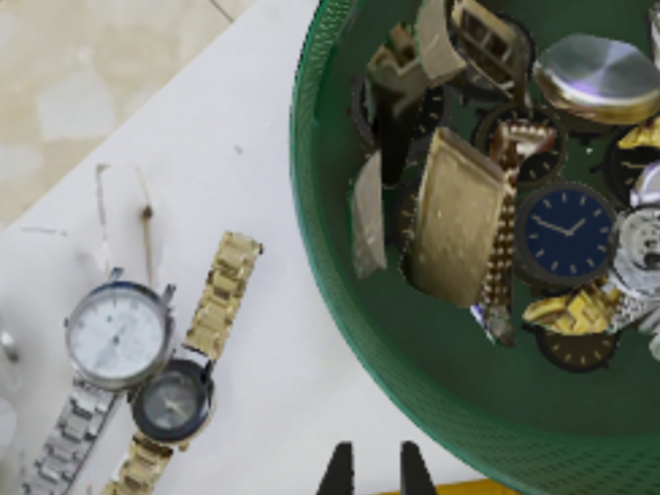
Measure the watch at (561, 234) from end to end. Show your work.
Physical size ≈ 3.8 cm
Endpoints: (553, 283), (570, 181)
Apparent size = √((570 − 553)² + (283 − 181)²) = 103 px
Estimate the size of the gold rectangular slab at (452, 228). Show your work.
Physical size ≈ 5.0 cm
Endpoints: (435, 297), (474, 148)
Apparent size = √((474 − 435)² + (297 − 148)²) = 154 px
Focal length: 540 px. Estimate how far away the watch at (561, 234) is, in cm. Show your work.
Depth = focal length × physical size / apparent size = 540 × 3.8 / 103 = 19.9 cm
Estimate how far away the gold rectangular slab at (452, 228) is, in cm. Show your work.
Depth = focal length × physical size / apparent size = 540 × 5.0 / 154 = 17.5 cm
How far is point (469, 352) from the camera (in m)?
0.211
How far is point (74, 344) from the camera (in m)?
0.196
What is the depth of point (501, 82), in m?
0.194
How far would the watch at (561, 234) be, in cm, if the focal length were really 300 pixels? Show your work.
Depth = focal length × physical size / apparent size = 300 × 3.8 / 103 = 11.1 cm
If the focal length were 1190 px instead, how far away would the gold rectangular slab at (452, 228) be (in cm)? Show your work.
Depth = focal length × physical size / apparent size = 1190 × 5.0 / 154 = 38.6 cm
